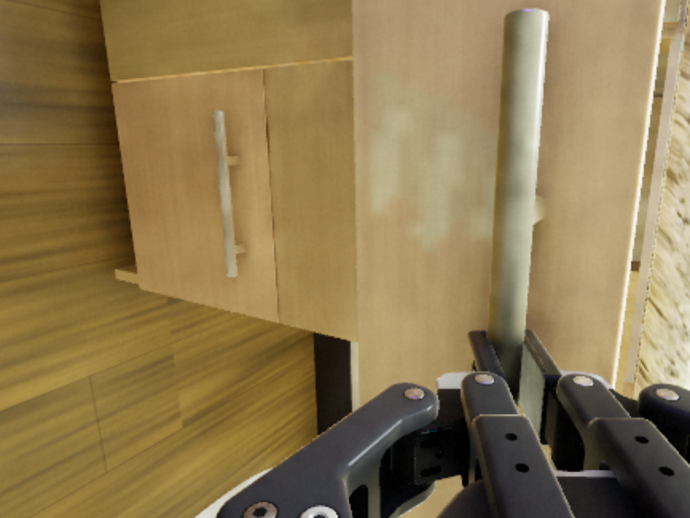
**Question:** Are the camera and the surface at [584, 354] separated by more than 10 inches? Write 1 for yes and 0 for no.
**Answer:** 0

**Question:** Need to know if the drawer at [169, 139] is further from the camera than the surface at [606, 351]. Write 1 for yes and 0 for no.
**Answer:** 1

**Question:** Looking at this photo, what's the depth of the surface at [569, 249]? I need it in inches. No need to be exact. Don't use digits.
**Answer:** six inches

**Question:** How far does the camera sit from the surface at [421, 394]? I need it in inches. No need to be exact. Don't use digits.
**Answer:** four inches

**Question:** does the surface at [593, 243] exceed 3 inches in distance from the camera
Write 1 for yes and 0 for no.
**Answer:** 1

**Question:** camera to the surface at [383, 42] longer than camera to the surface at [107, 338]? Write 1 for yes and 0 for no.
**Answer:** 0

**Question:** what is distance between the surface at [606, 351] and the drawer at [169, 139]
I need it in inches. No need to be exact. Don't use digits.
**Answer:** twenty-five inches

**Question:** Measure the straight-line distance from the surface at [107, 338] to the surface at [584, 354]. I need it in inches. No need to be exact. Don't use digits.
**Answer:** thirty-four inches

